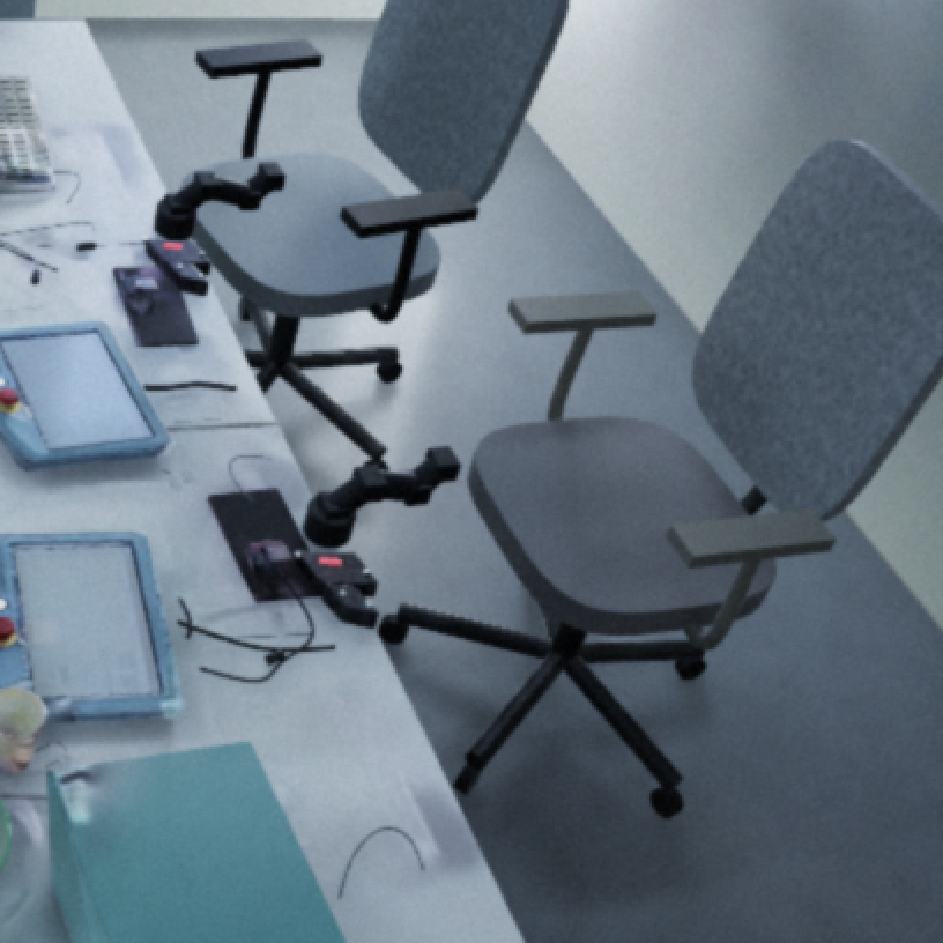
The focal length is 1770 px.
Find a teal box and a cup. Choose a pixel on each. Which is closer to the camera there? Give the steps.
Teal box: at (255, 930), depth ≈ 175.4 cm
Cup: at (12, 736), depth ≈ 206.8 cm
Depths: 175.4 < 206.8
Closer to the camera: teal box
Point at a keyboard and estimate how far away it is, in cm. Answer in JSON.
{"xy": [19, 151], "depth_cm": 301.8}
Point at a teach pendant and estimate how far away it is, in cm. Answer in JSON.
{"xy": [95, 414], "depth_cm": 250.1}
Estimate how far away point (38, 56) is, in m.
3.32
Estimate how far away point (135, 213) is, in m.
2.97
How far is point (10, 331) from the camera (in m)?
2.61
